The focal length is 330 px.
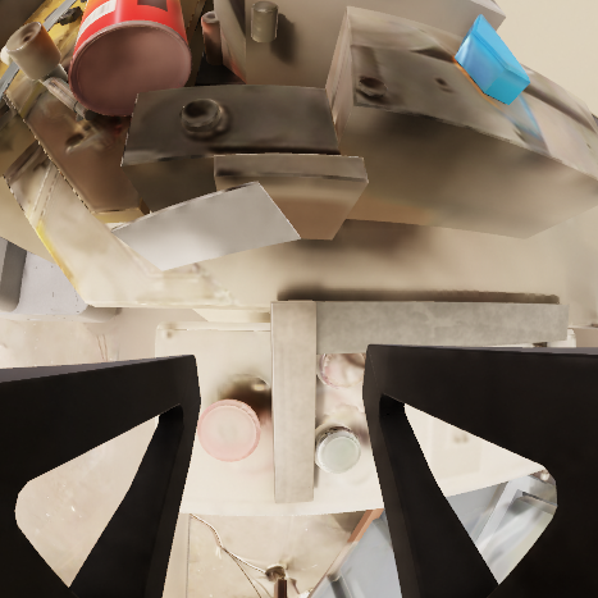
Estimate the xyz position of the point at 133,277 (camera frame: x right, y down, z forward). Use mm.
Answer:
(-101, -15, 183)

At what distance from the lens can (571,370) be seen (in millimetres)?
19

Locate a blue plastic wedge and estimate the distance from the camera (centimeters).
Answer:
(491, 72), 10.1 centimeters

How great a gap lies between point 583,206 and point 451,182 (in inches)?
4.19

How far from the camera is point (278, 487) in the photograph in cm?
17.2

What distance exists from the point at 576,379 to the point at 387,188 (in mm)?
160

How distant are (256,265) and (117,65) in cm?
14.4

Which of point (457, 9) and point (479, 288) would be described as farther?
point (479, 288)

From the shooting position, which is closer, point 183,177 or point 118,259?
point 183,177

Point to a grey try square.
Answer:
(501, 327)

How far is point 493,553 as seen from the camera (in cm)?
29.3

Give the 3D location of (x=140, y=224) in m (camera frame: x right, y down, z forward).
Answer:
(-0.056, -0.027, 0.105)

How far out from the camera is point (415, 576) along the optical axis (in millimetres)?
37

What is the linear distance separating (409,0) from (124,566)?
223 mm

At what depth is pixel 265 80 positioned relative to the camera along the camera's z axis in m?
0.172

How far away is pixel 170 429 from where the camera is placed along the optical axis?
0.202 ft

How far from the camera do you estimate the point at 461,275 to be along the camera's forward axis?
210 millimetres

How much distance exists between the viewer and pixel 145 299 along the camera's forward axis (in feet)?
0.596
